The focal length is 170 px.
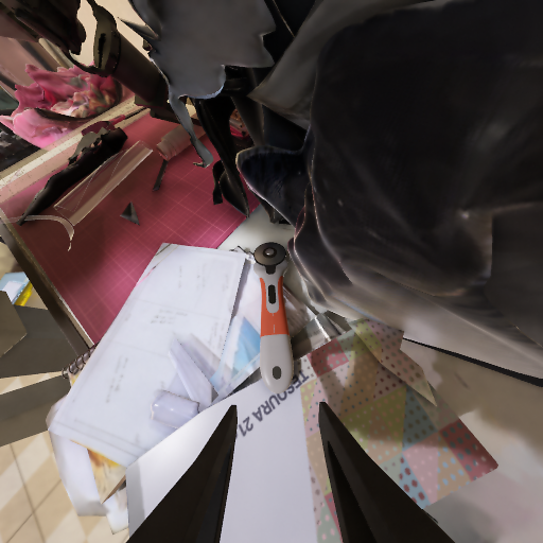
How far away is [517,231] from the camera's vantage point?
0.067m

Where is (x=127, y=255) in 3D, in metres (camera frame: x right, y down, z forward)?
(-0.249, -0.028, 0.289)

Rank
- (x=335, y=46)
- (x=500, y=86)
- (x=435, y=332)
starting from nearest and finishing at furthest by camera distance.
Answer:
(x=500, y=86), (x=335, y=46), (x=435, y=332)

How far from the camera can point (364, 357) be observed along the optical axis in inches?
6.20

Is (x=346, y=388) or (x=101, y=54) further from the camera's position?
(x=101, y=54)

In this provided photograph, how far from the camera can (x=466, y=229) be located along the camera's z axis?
0.227ft

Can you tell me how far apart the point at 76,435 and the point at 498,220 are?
354mm

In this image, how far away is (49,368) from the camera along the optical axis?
17.30 inches

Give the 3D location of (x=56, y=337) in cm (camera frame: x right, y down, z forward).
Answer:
(-53.8, 16.6, 41.8)

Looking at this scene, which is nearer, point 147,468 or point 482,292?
point 482,292

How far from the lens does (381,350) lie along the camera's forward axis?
155 millimetres

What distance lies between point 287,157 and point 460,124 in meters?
0.116

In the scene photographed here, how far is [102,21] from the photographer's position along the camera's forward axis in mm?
240

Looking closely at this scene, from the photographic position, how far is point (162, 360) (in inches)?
7.51

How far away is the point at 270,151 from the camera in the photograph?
0.151 m

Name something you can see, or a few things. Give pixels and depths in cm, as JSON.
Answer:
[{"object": "clear plastic sheet", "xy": [76, 200], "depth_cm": 33.4}, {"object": "white papers", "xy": [195, 301], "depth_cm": 21.8}]

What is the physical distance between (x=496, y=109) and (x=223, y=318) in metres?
0.235

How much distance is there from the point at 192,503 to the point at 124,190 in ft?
1.629
